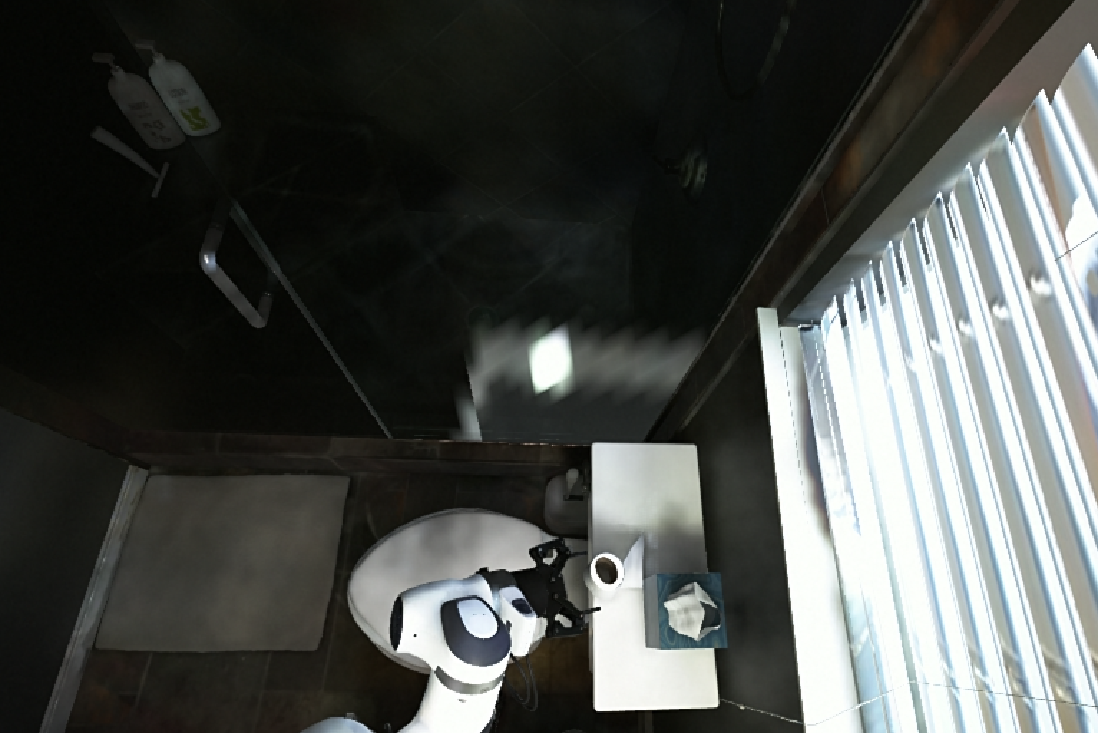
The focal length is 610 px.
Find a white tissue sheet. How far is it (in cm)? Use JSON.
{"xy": [691, 613], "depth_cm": 91.5}
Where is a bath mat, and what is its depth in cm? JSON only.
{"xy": [271, 581], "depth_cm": 173.0}
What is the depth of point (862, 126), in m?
0.677
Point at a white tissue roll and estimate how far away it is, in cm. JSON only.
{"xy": [614, 567], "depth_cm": 102.8}
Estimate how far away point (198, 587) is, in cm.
170.3
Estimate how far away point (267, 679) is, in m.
1.641
